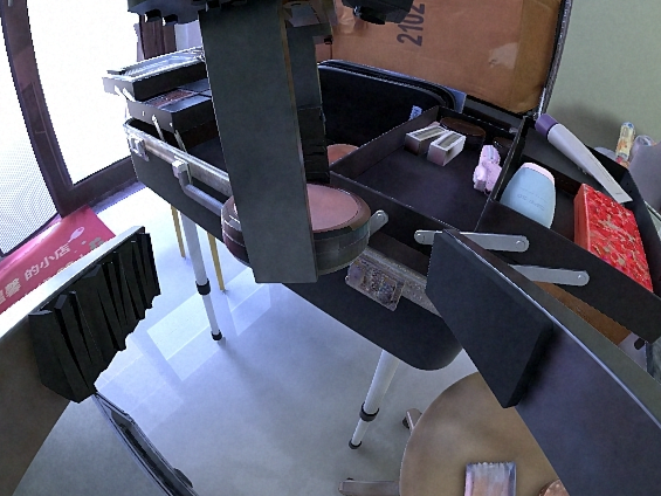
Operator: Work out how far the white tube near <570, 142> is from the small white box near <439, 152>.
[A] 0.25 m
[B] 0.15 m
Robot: B
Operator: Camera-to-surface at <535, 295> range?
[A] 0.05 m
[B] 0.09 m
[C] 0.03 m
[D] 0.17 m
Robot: A
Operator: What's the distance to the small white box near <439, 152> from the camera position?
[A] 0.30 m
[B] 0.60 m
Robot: A
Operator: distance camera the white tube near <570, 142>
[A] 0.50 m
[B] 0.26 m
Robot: B
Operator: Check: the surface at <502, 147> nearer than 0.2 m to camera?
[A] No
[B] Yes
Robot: A
